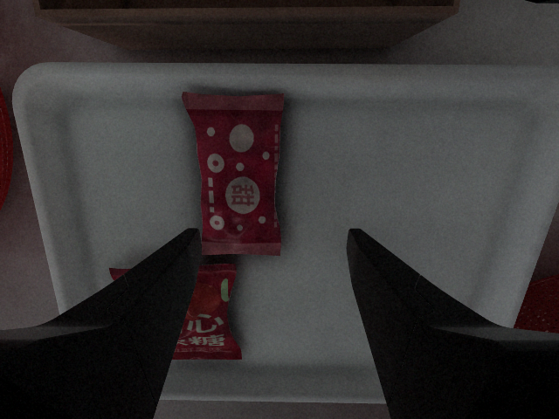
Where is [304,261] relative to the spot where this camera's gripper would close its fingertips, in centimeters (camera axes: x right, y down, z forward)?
(1.9, 2.3, 9.0)

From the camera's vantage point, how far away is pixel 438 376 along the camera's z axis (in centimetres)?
6.5

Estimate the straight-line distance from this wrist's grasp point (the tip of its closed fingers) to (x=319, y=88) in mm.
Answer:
94

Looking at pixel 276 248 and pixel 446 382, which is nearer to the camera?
pixel 446 382

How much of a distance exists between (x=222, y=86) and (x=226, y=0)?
4.30 inches

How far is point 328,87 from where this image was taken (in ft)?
0.559

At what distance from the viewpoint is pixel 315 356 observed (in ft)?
0.775

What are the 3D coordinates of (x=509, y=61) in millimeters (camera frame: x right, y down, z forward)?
(180, -116, 249)

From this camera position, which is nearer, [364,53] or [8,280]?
[364,53]

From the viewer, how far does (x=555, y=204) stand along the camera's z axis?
7.17 inches

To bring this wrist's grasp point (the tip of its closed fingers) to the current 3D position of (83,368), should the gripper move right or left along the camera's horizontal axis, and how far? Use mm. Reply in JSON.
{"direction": "left", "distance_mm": 34}

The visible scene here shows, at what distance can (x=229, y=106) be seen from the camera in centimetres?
17.3

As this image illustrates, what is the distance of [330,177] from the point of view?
0.194 metres

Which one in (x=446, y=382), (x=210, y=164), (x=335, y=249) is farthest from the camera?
(x=335, y=249)

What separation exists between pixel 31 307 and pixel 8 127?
184mm

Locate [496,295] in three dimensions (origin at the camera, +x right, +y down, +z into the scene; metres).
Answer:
(0.143, 0.057, 0.211)

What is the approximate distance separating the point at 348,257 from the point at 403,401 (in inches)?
1.93

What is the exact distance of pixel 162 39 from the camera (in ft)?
0.689

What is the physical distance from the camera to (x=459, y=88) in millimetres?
170

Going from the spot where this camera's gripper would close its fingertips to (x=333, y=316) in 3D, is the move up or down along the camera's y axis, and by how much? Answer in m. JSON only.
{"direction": "down", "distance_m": 0.064}

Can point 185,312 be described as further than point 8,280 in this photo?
No

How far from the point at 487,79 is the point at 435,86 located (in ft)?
0.081

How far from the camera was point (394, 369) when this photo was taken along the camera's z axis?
84 mm

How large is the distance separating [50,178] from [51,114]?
36 mm

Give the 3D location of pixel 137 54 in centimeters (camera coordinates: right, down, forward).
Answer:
(-11.1, -12.1, 24.9)

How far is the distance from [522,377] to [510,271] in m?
0.187

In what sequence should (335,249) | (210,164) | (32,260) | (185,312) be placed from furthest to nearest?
(32,260) > (335,249) > (210,164) > (185,312)
